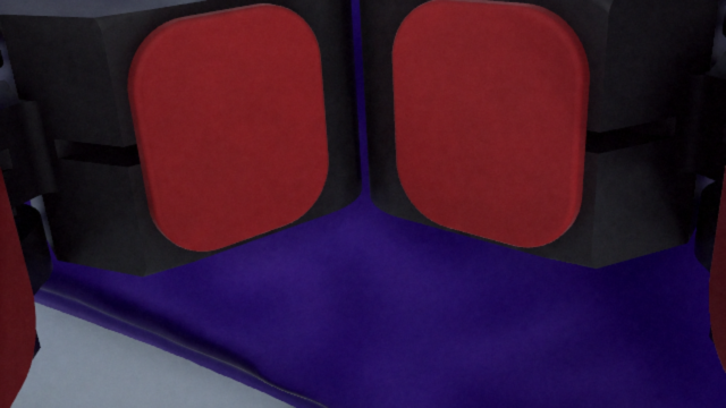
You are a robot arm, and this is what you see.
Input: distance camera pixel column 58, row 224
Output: ~119 mm
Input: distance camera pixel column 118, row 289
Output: ~182 mm
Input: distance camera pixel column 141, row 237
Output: ~113 mm
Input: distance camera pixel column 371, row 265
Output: ~177 mm
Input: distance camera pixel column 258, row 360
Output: ~181 mm
